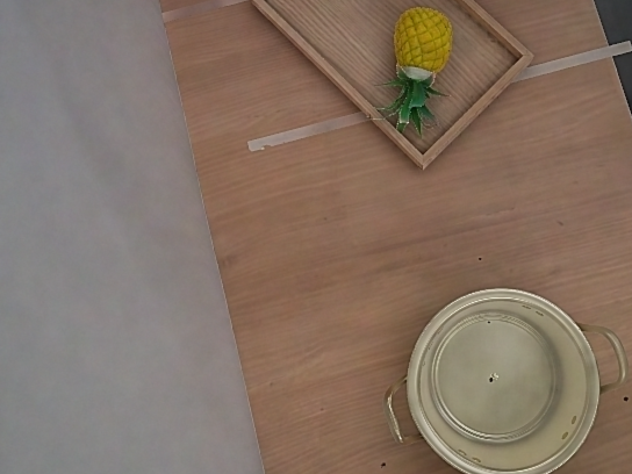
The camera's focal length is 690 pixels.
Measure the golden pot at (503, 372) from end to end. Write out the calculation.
Physical size ≈ 16.6 cm
Endpoints: (416, 344), (591, 427)
Size in pixels = √((591 − 416)² + (427 − 344)²) = 194 px
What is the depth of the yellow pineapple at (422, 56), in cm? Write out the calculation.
Physical size ≈ 12.1 cm
Endpoints: (398, 131), (437, 12)
Size in pixels = √((437 − 398)² + (131 − 12)²) = 125 px
Distance from the camera = focal length × physical size ÷ size in pixels = 690 × 12.1 ÷ 125 = 66.8 cm
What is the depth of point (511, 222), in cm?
69.7
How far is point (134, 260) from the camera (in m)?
0.480
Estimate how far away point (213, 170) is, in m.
0.721
